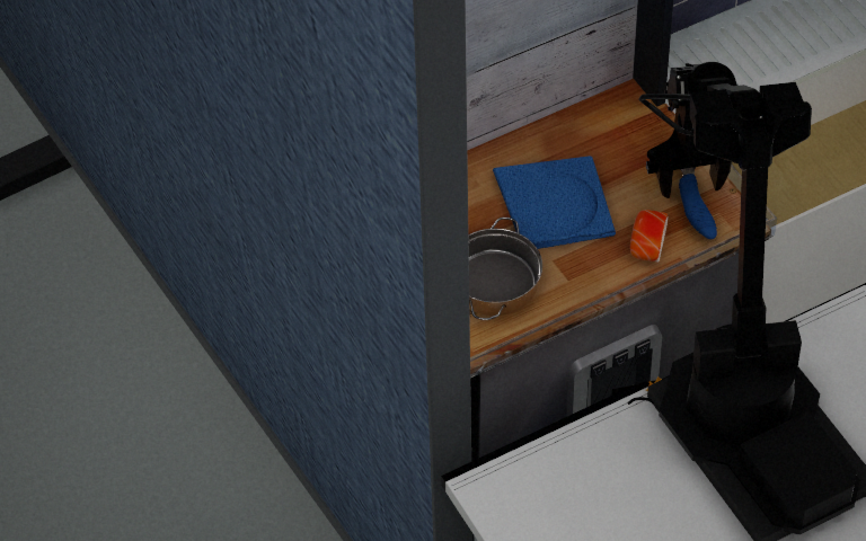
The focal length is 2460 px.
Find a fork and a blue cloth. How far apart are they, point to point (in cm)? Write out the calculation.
Fork: at (690, 196), depth ≈ 267.0 cm
Blue cloth: at (559, 203), depth ≈ 268.1 cm
Difference across the image ≈ 14.1 cm
Depth difference = 268.1 − 267.0 = 1.1 cm
Straight-line distance = √(difference across the image² + depth difference²) = √(14.1² + 1.1²) = 14.1 cm
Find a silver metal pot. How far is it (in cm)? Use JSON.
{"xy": [515, 283], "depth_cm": 261.8}
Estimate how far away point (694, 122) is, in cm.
229.6
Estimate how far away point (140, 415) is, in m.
3.19
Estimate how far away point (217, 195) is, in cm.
283.4
